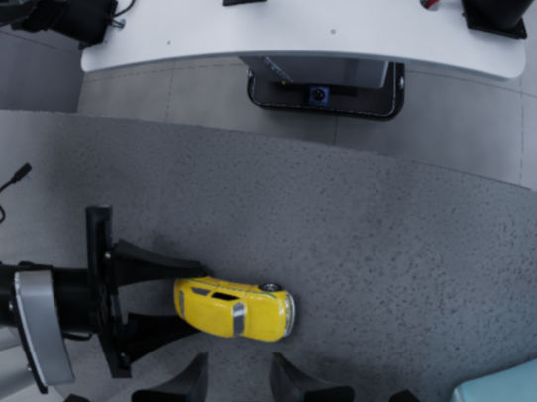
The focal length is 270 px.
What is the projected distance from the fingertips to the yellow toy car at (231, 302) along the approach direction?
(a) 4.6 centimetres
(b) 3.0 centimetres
b
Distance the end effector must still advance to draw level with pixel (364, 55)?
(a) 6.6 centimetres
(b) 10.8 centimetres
a
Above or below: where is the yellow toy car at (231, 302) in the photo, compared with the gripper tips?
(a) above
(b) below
a
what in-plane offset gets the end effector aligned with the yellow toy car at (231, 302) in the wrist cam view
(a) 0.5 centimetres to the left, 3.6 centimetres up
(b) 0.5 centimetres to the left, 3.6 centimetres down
a
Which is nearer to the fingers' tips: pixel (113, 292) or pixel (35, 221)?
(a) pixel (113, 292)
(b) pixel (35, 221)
a
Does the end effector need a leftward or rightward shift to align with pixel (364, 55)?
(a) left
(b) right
b
